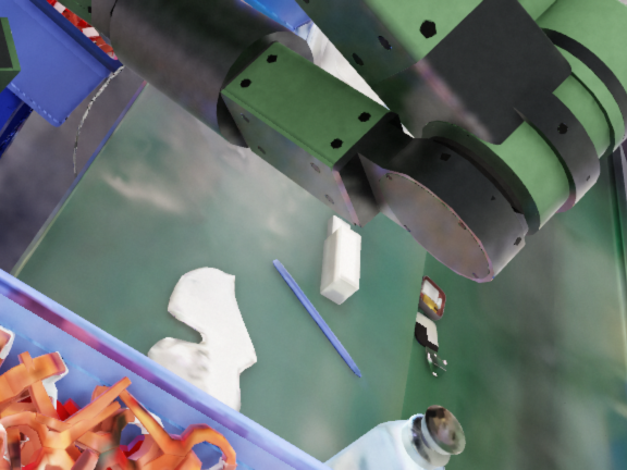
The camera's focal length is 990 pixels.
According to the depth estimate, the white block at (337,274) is 96.7 centimeters from the camera.
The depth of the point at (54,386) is 56.7 centimeters.
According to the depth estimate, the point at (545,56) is 38.2 centimeters from the camera.
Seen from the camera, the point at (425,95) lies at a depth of 38.5 centimeters.
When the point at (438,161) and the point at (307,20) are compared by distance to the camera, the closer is the point at (438,161).
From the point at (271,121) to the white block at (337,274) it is 55.2 centimeters.
